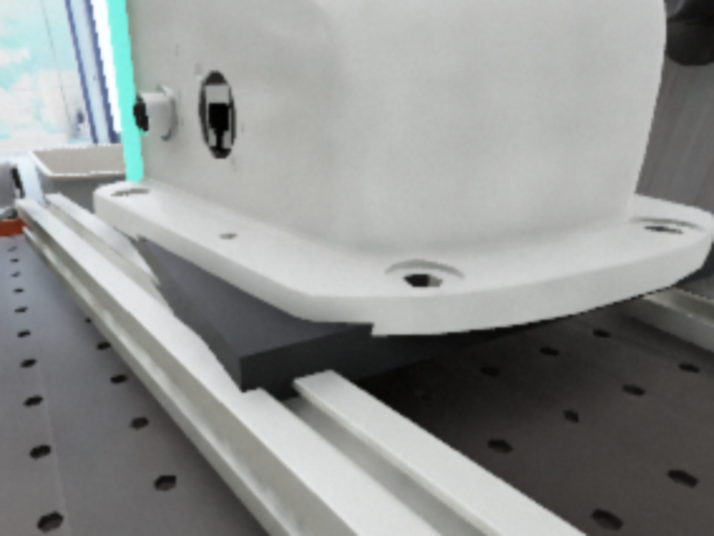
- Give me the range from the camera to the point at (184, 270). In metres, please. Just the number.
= 0.126
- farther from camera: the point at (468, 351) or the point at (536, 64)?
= point at (468, 351)
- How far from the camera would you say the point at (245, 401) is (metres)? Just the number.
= 0.084
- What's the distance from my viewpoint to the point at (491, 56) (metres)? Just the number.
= 0.120
